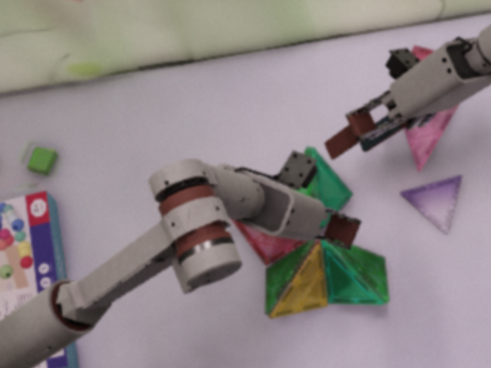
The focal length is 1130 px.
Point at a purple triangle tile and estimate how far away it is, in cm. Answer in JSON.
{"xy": [429, 202], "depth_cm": 127.4}
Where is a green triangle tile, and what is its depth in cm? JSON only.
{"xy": [337, 291], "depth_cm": 124.2}
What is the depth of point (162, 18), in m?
1.324
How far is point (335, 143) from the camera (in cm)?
120.7
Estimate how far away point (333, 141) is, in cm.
121.0
